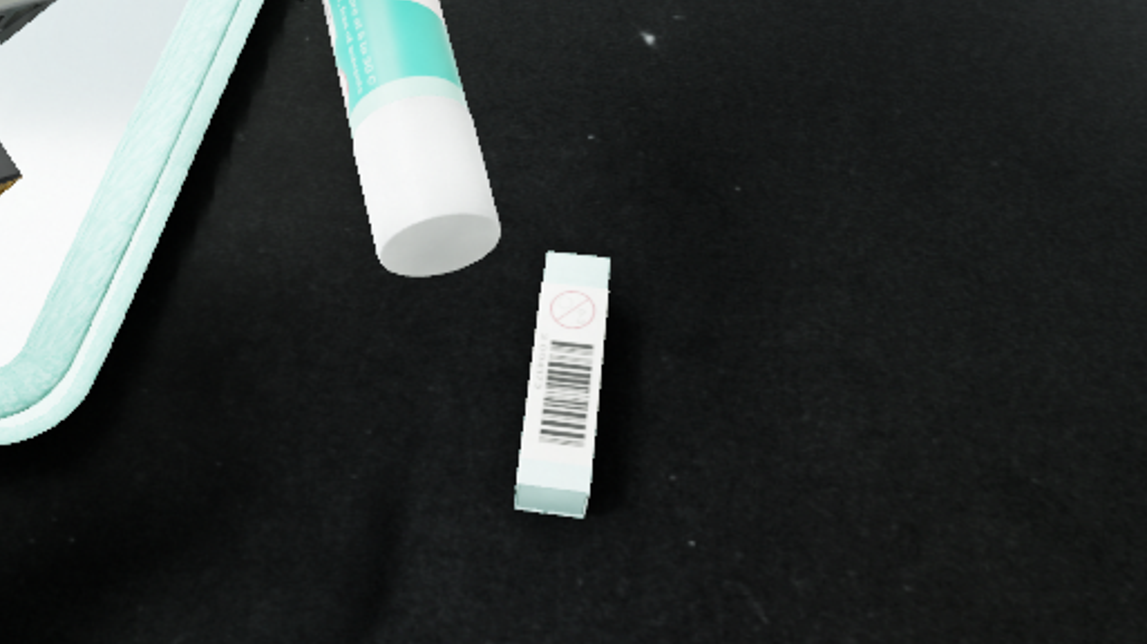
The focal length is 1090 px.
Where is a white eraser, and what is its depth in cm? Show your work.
Location: (569, 387)
Edge pixels: (550, 514), (578, 255)
Span in the image = sqrt((578 - 550)^2 + (514 - 255)^2) = 261 px
True span: about 6.0 cm
Depth = focal length * true span / span in the image = 1090 * 6.0 / 261 = 25.1 cm
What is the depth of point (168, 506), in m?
0.242
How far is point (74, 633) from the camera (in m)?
0.229
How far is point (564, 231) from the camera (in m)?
0.273
